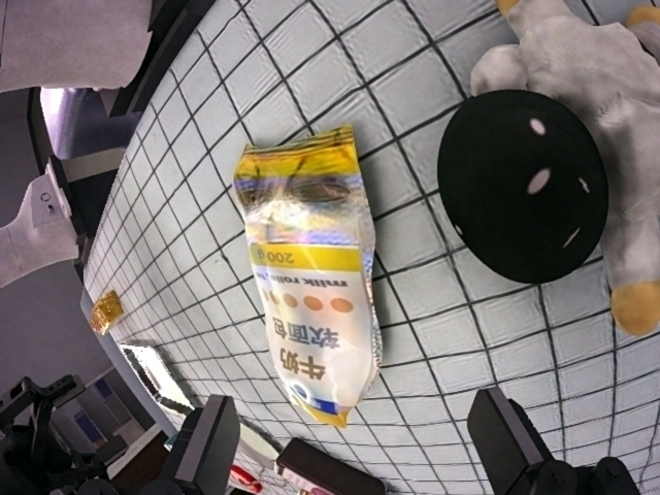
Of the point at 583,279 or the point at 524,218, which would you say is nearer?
the point at 524,218

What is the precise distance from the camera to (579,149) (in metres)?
0.07

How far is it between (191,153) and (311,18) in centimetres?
15.5

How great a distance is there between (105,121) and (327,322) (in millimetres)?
533

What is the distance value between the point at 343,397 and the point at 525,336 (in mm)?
132

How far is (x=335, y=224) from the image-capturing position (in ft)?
0.54

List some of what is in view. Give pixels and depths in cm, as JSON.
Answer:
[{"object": "red disc", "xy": [239, 475], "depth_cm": 53.4}, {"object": "tray", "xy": [162, 381], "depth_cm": 53.2}, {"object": "dark bottle", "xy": [337, 480], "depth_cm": 29.7}, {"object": "gold biscuit package", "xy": [107, 317], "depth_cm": 45.5}]

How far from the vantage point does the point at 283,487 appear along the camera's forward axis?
46.4 centimetres

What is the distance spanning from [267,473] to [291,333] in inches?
18.55

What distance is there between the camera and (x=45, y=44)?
0.431ft

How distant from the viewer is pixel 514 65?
0.10 m

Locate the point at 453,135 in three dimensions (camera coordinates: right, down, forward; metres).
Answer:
(0.045, -0.041, 0.101)

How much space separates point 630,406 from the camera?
0.14 m

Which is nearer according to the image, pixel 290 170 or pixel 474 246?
pixel 474 246

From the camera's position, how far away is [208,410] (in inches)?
3.22

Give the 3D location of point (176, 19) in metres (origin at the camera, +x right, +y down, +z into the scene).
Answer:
(-0.141, -0.210, 0.206)

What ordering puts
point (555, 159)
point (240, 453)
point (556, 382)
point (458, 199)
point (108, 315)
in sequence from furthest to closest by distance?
point (240, 453), point (108, 315), point (556, 382), point (458, 199), point (555, 159)

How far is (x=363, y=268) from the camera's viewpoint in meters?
0.17
